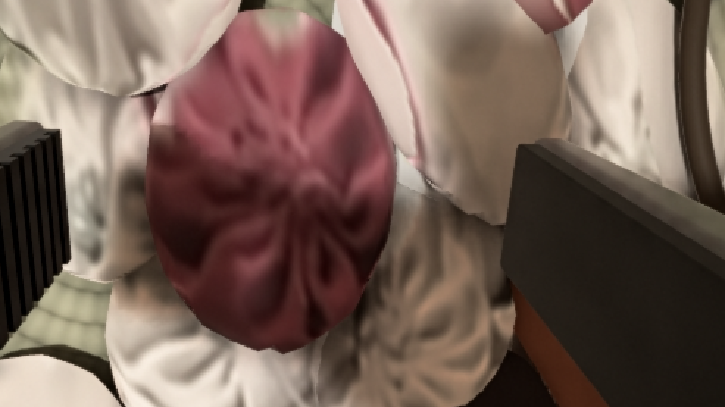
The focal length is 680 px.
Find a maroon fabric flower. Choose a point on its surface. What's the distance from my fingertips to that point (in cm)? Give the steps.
Where the fingertips would meet: pixel (290, 184), depth ~ 11.1 cm
Maroon fabric flower: pixel (250, 128), depth ~ 14.0 cm
Ahead = object depth - fingertip depth = 14.0 - 11.1 = 2.9 cm
Right of the fingertips ~ -0.9 cm
Down from the fingertips ~ -1.3 cm
Straight-line distance = sqrt(ahead**2 + right**2 + down**2) = sqrt(2.9**2 + (-0.9)**2 + (-1.3)**2) = 3.3 cm
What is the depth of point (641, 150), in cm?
15.4
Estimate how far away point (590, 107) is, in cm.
15.3
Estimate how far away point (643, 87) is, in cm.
15.4
